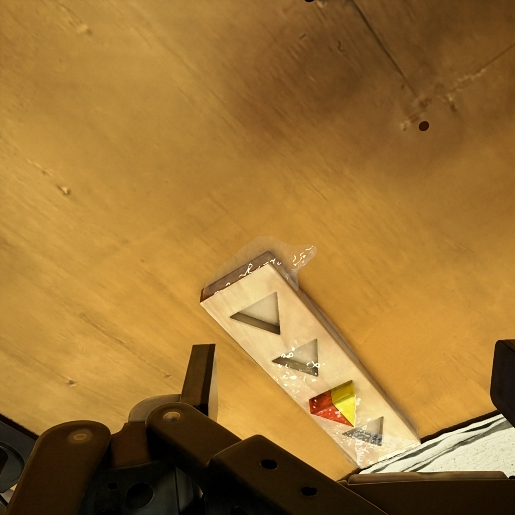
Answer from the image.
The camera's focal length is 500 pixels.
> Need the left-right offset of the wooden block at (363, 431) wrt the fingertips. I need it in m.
0.053 m to the right.
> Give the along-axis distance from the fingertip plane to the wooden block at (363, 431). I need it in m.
About 0.167 m.
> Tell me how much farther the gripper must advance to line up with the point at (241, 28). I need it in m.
About 0.107 m.
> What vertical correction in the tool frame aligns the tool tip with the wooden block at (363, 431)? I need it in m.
0.145 m down.
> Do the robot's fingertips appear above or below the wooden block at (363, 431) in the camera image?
Above.
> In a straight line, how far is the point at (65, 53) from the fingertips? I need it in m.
About 0.196 m.
